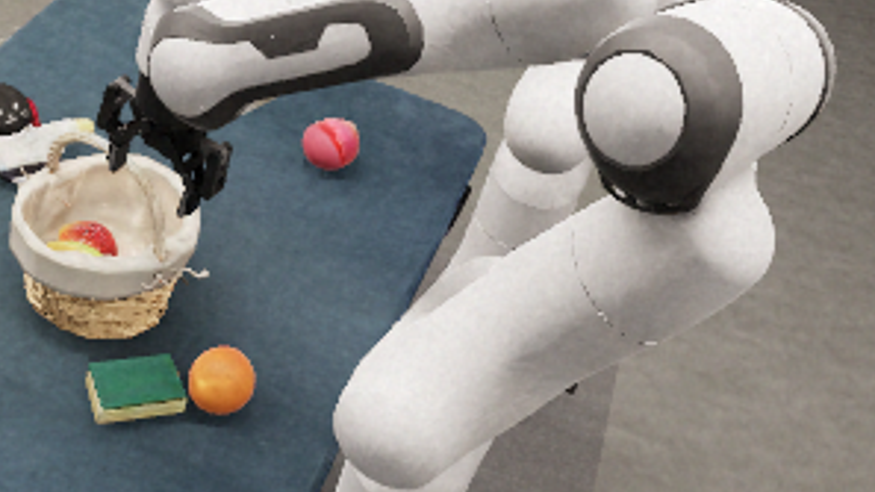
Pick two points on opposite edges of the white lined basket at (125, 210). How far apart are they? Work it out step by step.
Real span ≈ 22.8 cm
Edge pixels: (32, 303), (167, 167)
Apparent span = √((167 - 32)² + (303 - 167)²) = 192 px
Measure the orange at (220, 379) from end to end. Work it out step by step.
Real span ≈ 7.5 cm
Edge pixels: (220, 347), (220, 415)
Apparent span = 415 - 347 = 68 px
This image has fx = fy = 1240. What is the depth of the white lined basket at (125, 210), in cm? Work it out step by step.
Depth = focal length × real span / apparent span = 1240 × 22.8 / 192 = 147.2 cm
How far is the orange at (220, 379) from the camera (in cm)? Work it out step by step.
Depth = focal length × real span / apparent span = 1240 × 7.5 / 68 = 136.8 cm
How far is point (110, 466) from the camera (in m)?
1.319
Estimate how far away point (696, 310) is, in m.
0.830
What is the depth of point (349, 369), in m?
1.495
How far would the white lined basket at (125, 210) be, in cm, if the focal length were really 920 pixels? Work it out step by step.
Depth = focal length × real span / apparent span = 920 × 22.8 / 192 = 109.2 cm
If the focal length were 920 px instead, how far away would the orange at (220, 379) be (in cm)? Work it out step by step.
Depth = focal length × real span / apparent span = 920 × 7.5 / 68 = 101.5 cm
